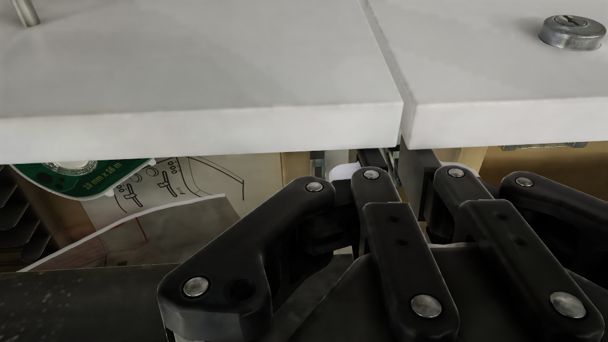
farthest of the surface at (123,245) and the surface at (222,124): the surface at (123,245)
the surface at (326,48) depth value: 0.164 m
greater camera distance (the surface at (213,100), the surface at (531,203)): the surface at (213,100)
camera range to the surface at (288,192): 0.117 m
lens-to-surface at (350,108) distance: 0.134 m
